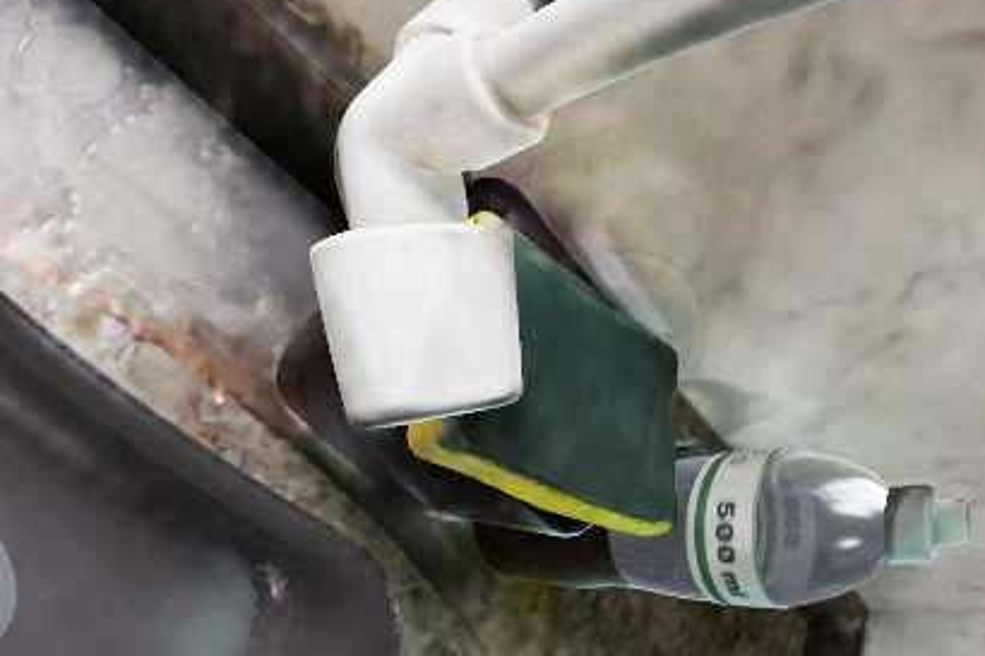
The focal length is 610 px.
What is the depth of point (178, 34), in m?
0.21
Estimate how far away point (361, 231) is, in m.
0.11
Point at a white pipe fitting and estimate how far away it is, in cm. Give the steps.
Location: (412, 294)
Opposite edges: (407, 223), (435, 417)
Size in pixels = √((435 − 407)² + (417 − 223)²) = 196 px
Real size ≈ 3.8 cm
Depth = focal length × real size ÷ size in pixels = 610 × 3.8 ÷ 196 = 11.8 cm
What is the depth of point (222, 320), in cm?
24.4
